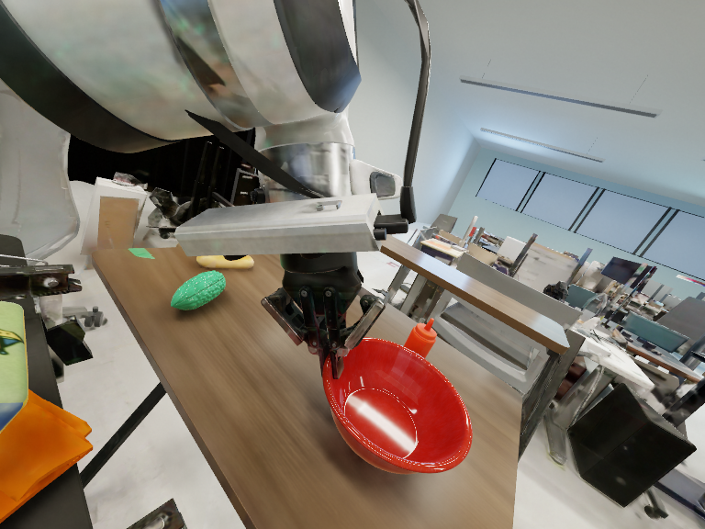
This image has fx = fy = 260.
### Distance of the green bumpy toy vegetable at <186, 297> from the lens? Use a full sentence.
From the viewpoint of this photo, the green bumpy toy vegetable at <186, 297> is 13.7 inches away.

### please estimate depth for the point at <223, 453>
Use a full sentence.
In this image, the depth of the point at <223, 453> is roughly 9.1 inches.

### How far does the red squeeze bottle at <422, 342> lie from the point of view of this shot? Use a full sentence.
Measured from the camera, the red squeeze bottle at <422, 342> is 14.2 inches away.

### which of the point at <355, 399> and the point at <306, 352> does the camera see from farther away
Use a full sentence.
Of the point at <355, 399> and the point at <306, 352>, the one farther from the camera is the point at <306, 352>.

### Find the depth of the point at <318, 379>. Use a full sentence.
The distance from the camera to the point at <318, 379> is 13.4 inches.

